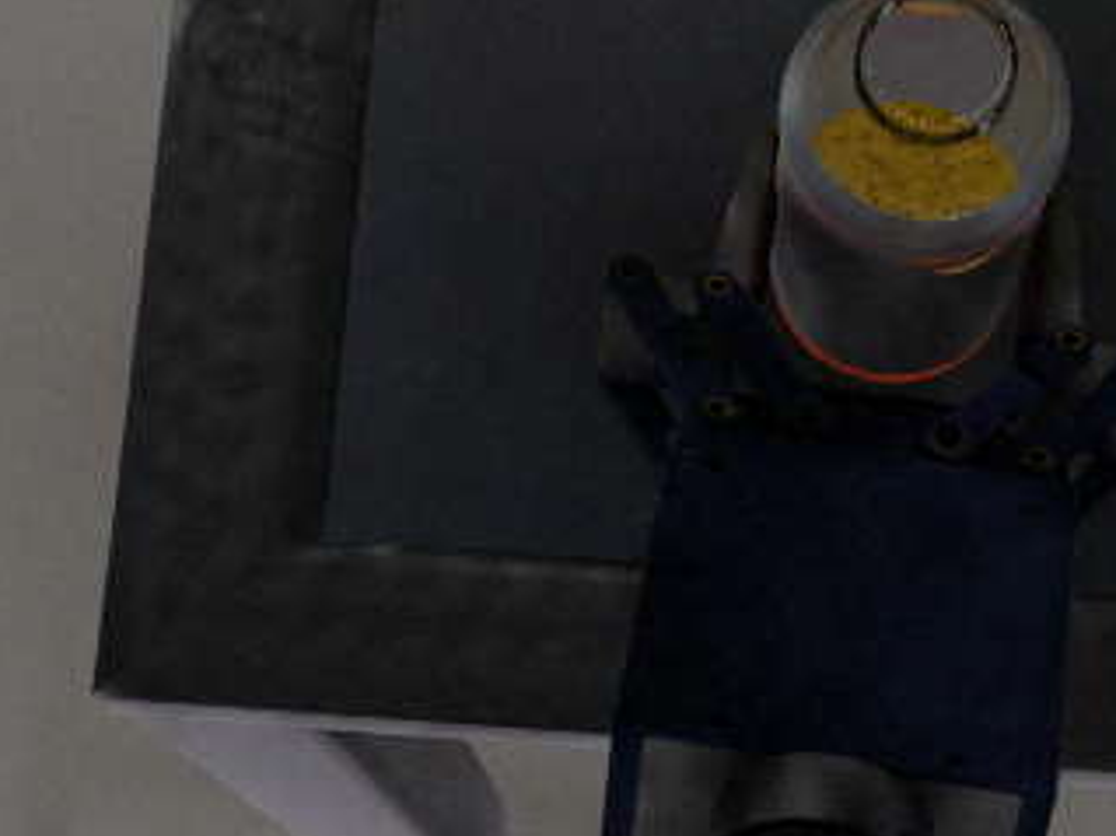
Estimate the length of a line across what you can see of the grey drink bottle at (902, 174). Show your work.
Physical size ~ 5.9 cm
Edges: (776, 166), (1052, 184)
Size in the image = sqrt((1052 - 776)**2 + (184 - 166)**2) = 277 px
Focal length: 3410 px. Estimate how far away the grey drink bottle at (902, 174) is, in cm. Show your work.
Depth = focal length * physical size / size in the image = 3410 * 5.9 / 277 = 72.6 cm
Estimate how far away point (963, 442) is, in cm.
68.2
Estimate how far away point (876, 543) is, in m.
0.655
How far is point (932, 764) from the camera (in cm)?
61.6
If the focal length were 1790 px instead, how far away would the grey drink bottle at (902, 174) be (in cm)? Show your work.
Depth = focal length * physical size / size in the image = 1790 * 5.9 / 277 = 38.1 cm
